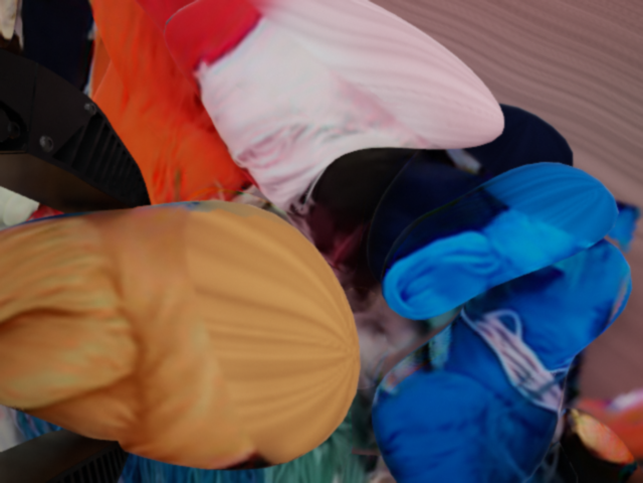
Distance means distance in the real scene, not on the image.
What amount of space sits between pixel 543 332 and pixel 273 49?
21.5 centimetres

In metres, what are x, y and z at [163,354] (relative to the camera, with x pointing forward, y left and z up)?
(0.146, 0.047, -0.034)

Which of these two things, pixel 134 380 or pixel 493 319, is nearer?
pixel 134 380

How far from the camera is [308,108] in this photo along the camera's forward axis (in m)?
0.288

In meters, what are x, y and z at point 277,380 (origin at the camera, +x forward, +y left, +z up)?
(0.150, 0.013, -0.043)

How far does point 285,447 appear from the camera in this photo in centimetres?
15.4

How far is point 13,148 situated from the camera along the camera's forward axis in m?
0.110

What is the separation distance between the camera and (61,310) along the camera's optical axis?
14.5cm

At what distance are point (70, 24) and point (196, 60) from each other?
21.8 cm

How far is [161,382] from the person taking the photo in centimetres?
14.6

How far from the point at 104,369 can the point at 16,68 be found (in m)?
0.085

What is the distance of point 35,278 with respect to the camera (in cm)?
14.6

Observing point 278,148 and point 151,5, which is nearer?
point 278,148

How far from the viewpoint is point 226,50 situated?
0.977 feet

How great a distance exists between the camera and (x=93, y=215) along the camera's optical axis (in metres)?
0.154

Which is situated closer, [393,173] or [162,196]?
[393,173]

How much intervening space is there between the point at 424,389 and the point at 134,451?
161mm
